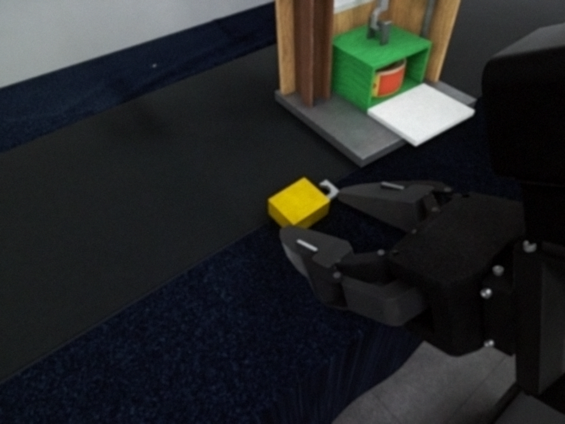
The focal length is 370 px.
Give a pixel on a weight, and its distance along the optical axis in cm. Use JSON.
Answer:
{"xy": [297, 212], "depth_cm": 33.4}

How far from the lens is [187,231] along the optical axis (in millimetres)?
352

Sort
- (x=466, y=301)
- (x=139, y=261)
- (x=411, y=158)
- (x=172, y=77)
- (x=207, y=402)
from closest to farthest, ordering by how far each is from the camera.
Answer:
(x=466, y=301), (x=207, y=402), (x=139, y=261), (x=411, y=158), (x=172, y=77)

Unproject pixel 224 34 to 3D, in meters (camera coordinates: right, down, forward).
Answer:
(-0.099, -0.304, 0.642)

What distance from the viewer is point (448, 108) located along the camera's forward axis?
1.399 feet

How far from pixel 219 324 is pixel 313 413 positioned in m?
0.130

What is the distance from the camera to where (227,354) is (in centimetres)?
27.5

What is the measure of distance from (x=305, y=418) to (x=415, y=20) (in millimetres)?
459

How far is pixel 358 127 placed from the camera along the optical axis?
16.60 inches

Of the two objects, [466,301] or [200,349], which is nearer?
[466,301]

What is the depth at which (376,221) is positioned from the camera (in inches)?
13.85

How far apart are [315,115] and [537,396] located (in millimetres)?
338

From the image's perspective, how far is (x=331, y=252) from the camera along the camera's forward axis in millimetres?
250

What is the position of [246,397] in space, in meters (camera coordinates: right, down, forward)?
(-0.024, 0.126, 0.255)

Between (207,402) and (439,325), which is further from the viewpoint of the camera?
(207,402)

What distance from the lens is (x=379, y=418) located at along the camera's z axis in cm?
88.2

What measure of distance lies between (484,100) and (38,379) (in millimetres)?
325

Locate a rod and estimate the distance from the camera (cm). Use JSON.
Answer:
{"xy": [426, 22], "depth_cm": 43.0}

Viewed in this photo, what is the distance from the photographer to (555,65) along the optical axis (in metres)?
0.112
